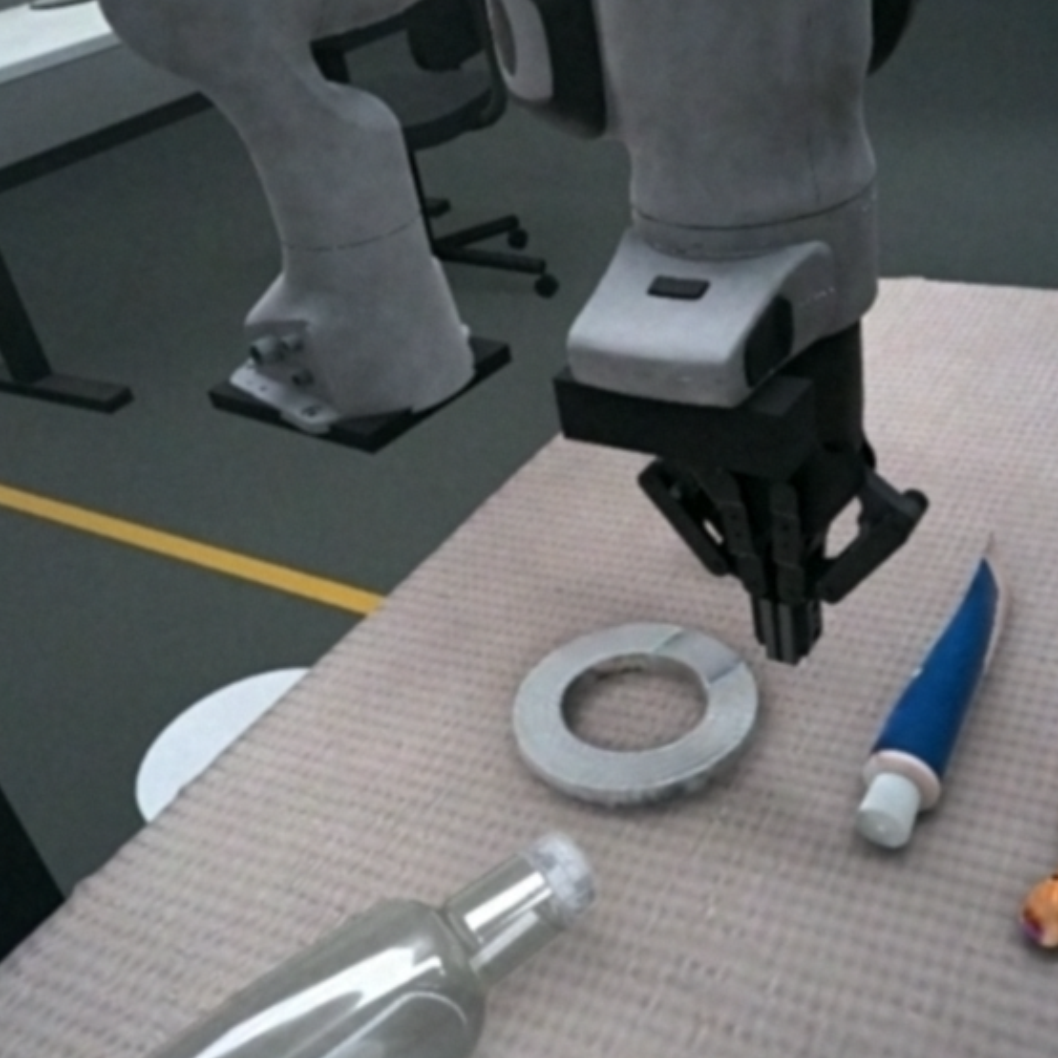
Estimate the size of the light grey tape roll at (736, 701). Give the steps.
Actual size ≈ 13.0 cm
Edges: (513, 715), (757, 715)
Size in the image = 757 − 513 = 244 px
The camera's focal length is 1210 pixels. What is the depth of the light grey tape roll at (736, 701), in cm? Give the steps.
Distance = focal length × actual size ÷ size in the image = 1210 × 13.0 ÷ 244 = 64.5 cm
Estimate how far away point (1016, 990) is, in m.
0.489
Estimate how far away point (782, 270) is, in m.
0.398
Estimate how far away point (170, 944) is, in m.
0.566
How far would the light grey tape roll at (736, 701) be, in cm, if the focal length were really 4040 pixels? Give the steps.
Distance = focal length × actual size ÷ size in the image = 4040 × 13.0 ÷ 244 = 215.2 cm
